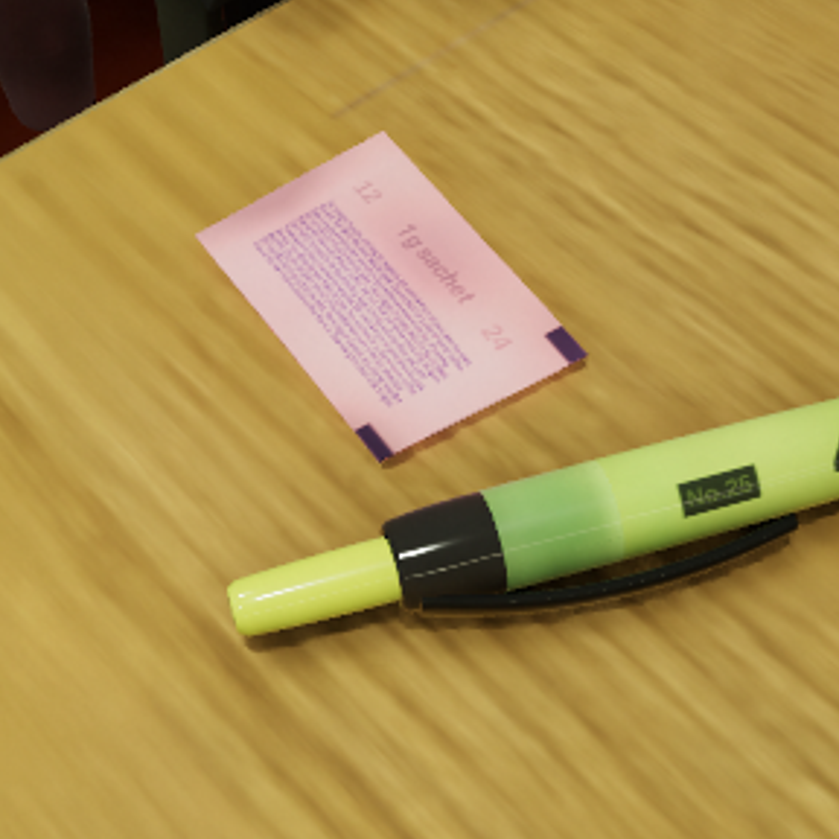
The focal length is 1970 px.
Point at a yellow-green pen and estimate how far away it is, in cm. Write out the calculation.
Position in the image: (598, 499)
Edges: (676, 439), (710, 570)
Span in the image = √((710 - 676)² + (570 - 439)²) = 135 px
Physical span ≈ 1.7 cm
Depth = focal length · physical span / span in the image = 1970 · 1.7 / 135 = 24.8 cm
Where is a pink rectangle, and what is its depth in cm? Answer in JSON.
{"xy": [377, 251], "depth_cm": 29.1}
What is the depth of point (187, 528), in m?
0.263
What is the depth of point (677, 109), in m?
0.313
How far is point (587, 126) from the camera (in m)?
0.311
